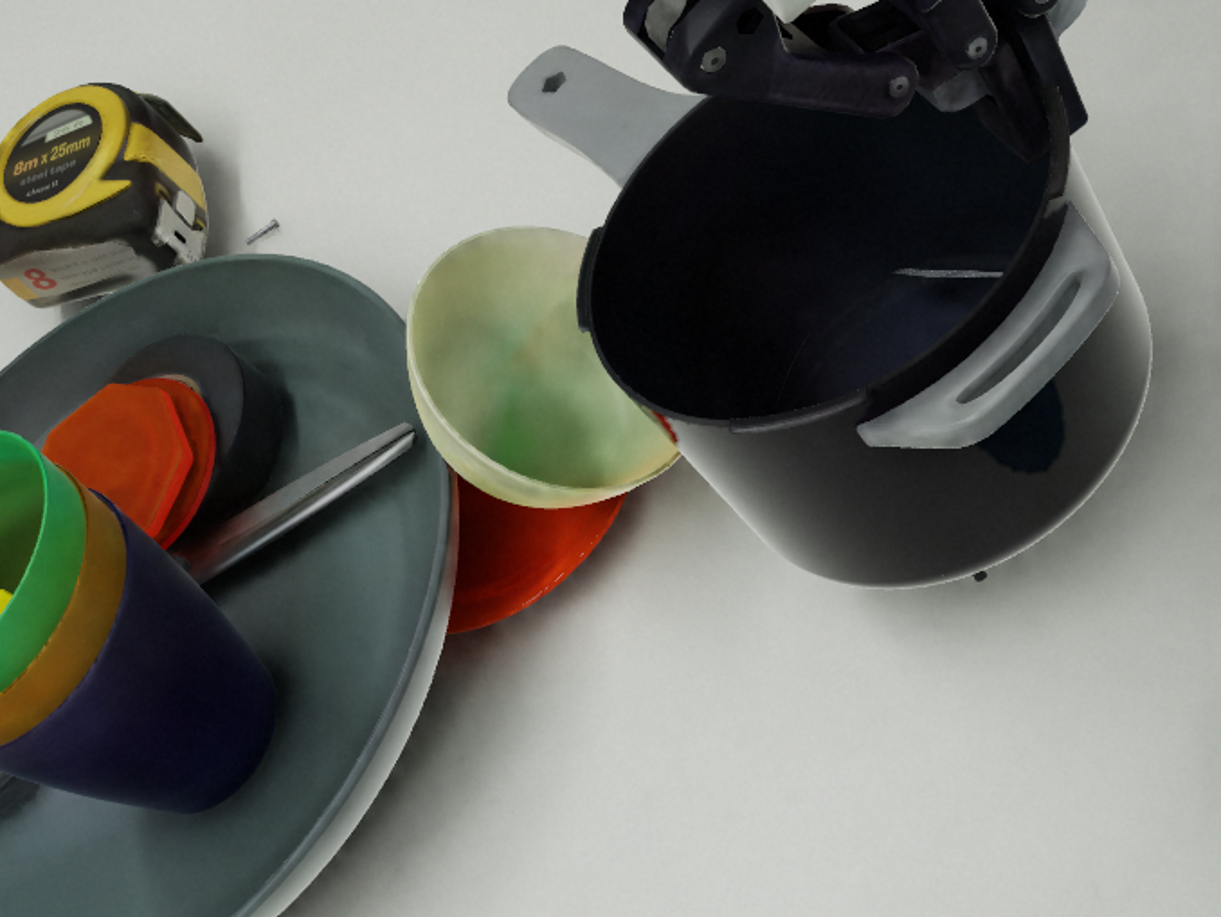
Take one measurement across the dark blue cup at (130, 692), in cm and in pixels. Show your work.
True size ≈ 6.4 cm
Opposite edges: (66, 792), (199, 587)
Apparent size = √((199 - 66)² + (792 - 587)²) = 244 px
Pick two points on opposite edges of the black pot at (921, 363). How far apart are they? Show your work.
True size ≈ 12.9 cm
Opposite edges: (576, 312), (1150, 330)
Apparent size = √((1150 - 576)² + (330 - 312)²) = 574 px
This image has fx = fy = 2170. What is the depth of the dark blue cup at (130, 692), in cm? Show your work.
Distance from the camera = focal length × true size / apparent size = 2170 × 6.4 / 244 = 56.9 cm
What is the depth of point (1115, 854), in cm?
48.4
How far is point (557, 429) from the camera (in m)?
0.595
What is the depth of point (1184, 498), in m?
0.519
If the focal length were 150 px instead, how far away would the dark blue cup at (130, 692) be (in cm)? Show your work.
Distance from the camera = focal length × true size / apparent size = 150 × 6.4 / 244 = 3.9 cm
